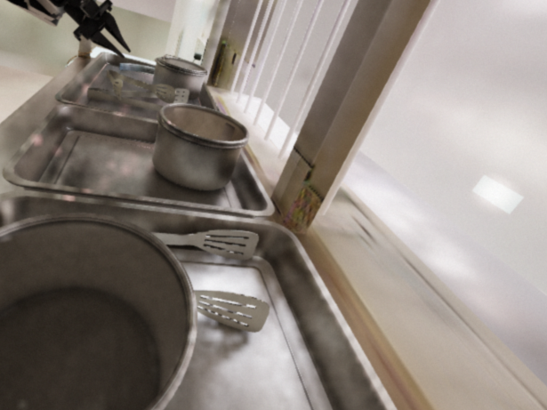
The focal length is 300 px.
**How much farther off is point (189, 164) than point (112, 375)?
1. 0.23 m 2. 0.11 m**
1

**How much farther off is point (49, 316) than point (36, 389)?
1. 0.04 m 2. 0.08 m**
1

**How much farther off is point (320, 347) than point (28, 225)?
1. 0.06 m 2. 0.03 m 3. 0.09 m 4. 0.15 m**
4

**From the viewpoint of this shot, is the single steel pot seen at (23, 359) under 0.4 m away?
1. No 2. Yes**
2

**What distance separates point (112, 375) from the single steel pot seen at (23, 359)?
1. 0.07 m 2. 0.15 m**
1

